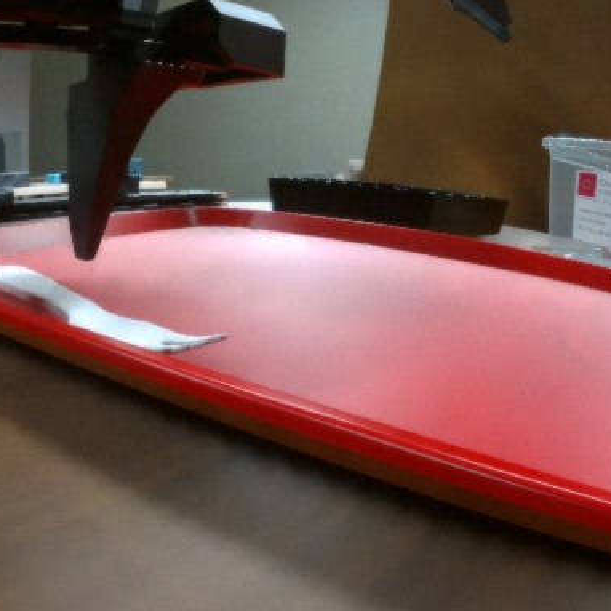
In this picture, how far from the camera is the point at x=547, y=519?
0.071 metres.
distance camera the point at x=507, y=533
0.081 metres.
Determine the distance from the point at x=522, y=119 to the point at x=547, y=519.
0.854 metres.
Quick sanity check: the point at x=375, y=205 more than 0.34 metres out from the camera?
Yep.
